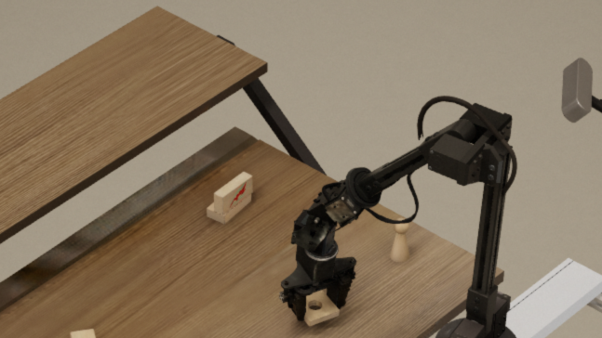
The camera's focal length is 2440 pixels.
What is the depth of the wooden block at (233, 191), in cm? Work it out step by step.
Physical size ≈ 6.4 cm
Opposite edges: (214, 207), (251, 178)
Size in pixels = √((251 - 214)² + (207 - 178)²) = 47 px
Distance from the camera = focal length · physical size / size in pixels = 2440 · 6.4 / 47 = 332.3 cm
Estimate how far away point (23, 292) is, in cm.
304.5
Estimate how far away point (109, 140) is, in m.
3.06
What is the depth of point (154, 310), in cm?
302.2
